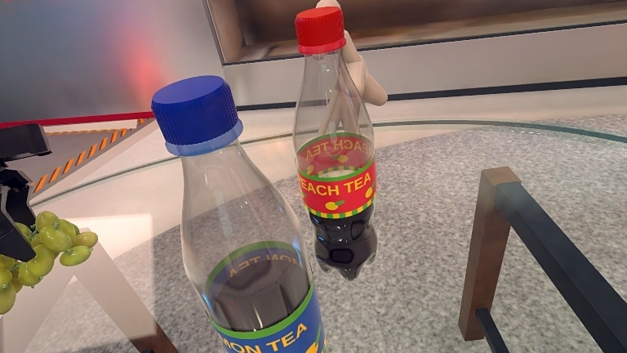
[request] Let me know whether the clear bottle near 327,159 exceeds 0.96 inches in width. Format: JSON
[reply] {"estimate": true}
[request] Where along the depth axis is the clear bottle near 327,159, counting from the camera, in inches? Format: JSON
[reply] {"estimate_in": 9.4}
